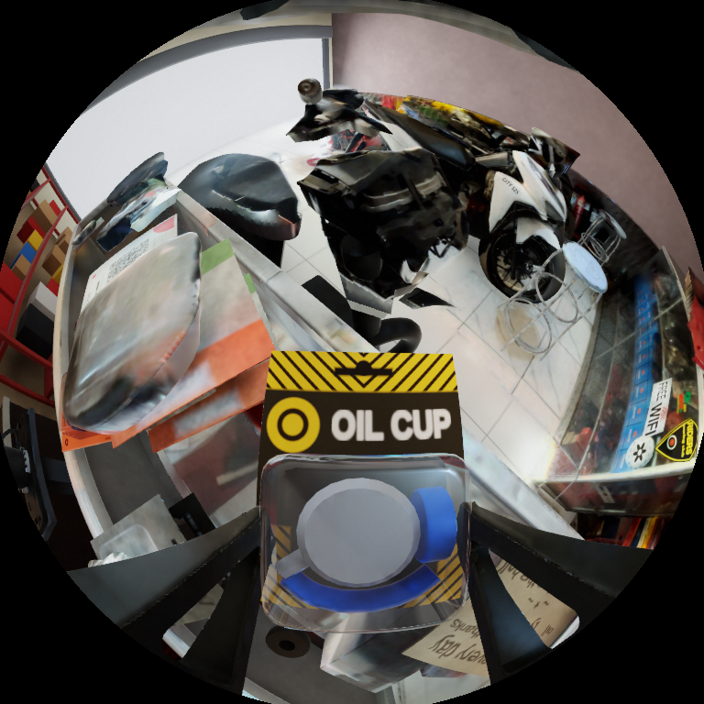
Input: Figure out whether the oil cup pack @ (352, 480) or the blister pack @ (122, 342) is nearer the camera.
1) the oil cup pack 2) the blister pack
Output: 1
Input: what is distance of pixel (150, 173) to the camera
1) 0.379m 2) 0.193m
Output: 1
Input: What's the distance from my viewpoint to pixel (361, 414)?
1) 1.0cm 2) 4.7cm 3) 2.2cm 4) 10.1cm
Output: 4
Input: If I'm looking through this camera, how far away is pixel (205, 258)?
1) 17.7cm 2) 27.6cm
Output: 1
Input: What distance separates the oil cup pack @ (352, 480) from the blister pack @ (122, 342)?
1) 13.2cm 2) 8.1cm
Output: 1
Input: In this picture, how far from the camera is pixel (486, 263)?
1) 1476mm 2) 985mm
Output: 1
